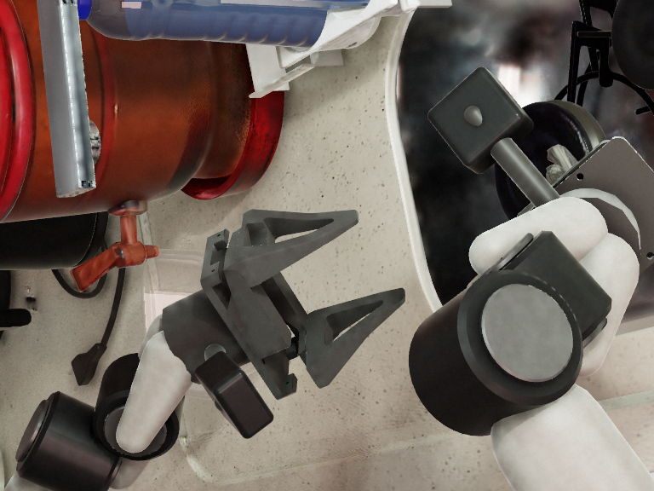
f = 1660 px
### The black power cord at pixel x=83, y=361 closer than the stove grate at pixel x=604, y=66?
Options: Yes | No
No

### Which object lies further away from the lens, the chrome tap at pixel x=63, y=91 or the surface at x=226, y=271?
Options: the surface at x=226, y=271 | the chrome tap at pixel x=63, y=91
the surface at x=226, y=271

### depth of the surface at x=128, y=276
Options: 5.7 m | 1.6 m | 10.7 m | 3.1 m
1.6 m

